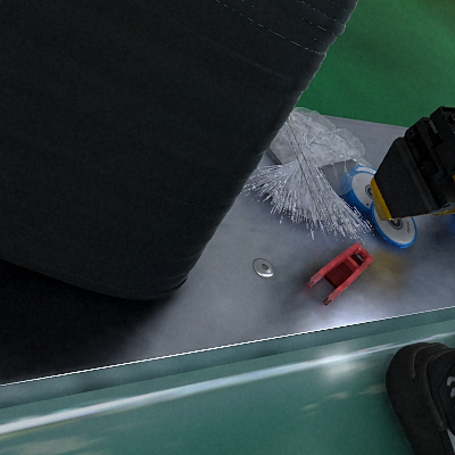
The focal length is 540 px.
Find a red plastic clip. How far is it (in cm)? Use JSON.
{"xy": [339, 272], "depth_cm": 39.5}
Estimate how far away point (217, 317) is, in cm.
32.0
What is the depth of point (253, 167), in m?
0.241
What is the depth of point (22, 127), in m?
0.222
